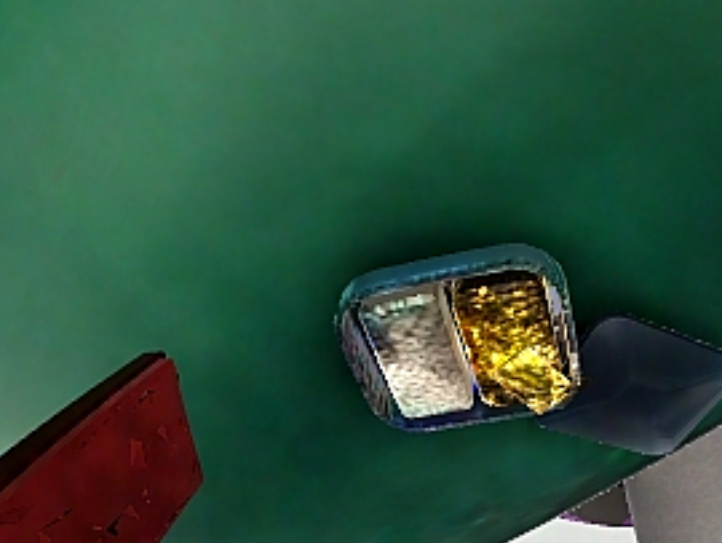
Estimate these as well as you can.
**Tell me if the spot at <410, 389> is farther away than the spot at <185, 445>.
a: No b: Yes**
b

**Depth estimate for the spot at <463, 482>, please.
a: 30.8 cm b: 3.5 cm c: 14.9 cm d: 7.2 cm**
c

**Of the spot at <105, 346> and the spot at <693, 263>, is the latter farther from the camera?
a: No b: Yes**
a

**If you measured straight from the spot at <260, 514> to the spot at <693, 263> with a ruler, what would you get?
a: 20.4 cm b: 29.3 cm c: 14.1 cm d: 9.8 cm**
c

